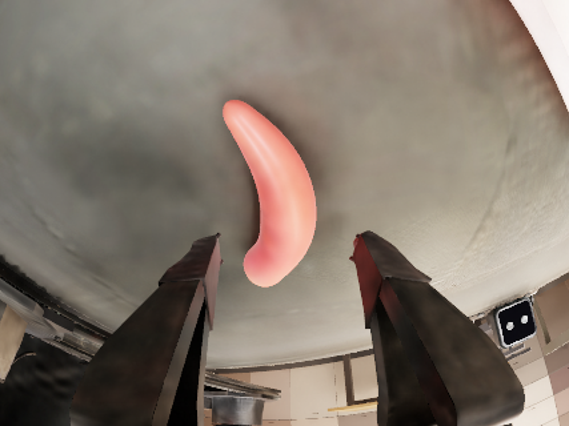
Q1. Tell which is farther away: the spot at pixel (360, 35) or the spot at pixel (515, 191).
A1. Of the spot at pixel (360, 35) and the spot at pixel (515, 191), the more distant from the viewpoint is the spot at pixel (515, 191).

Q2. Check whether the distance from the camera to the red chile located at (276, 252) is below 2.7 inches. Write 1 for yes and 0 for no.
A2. 0

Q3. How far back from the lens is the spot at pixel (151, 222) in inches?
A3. The spot at pixel (151, 222) is at a depth of 5.2 inches.

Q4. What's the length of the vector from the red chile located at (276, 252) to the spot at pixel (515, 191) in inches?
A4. As the crow flies, the red chile located at (276, 252) to the spot at pixel (515, 191) is 4.9 inches.

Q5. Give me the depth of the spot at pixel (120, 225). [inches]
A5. From where the picture was taken, the spot at pixel (120, 225) is about 5.3 inches away.

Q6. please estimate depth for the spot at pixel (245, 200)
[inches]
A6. Relative to the camera, the spot at pixel (245, 200) sits at a depth of 4.8 inches.

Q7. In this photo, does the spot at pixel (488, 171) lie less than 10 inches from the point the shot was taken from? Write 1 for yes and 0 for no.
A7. 1

